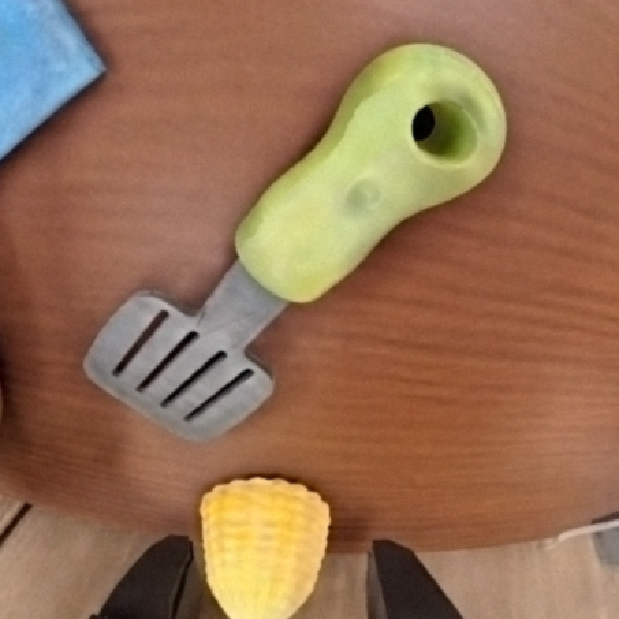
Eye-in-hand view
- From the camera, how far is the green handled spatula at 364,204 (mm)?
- 54 mm
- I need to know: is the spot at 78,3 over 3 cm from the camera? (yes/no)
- yes
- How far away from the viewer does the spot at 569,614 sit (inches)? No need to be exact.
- 4 in
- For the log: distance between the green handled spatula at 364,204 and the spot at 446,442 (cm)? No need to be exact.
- 7 cm
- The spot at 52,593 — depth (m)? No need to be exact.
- 0.09 m
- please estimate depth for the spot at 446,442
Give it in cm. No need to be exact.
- 10 cm
